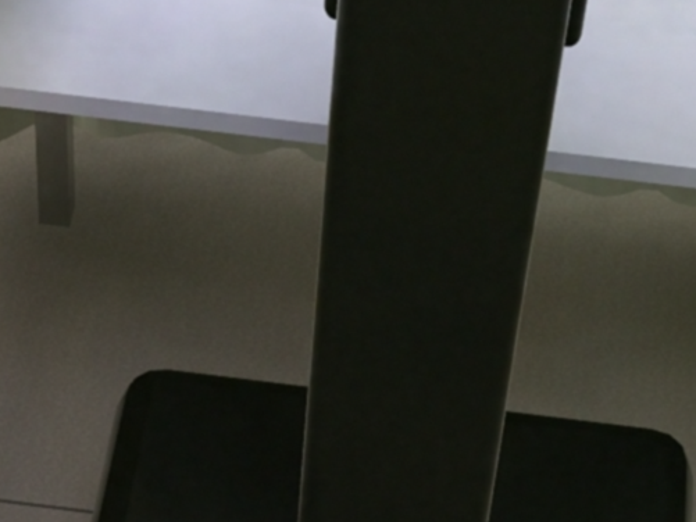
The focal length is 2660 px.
1. Depth to the spot at pixel 328,461, please. [m] Just the number.
2.05
2. What distance is the spot at pixel 75,482 from the camera at in m? Just the number.
2.82
3. what is distance between the spot at pixel 578,374 and the spot at pixel 420,158
[m] Just the number.
1.20
4. distance camera the spot at pixel 628,320
[m] Just the number.
3.03
5. Depth of the spot at pixel 288,282 from the viewer in m? Just the number.
3.04
6. Of the two, the spot at pixel 285,279 and the spot at pixel 420,158, which is closest to the camera?
spot at pixel 420,158
7. How far off is the spot at pixel 578,374 from whoever took this picture in m? Just the number.
2.97
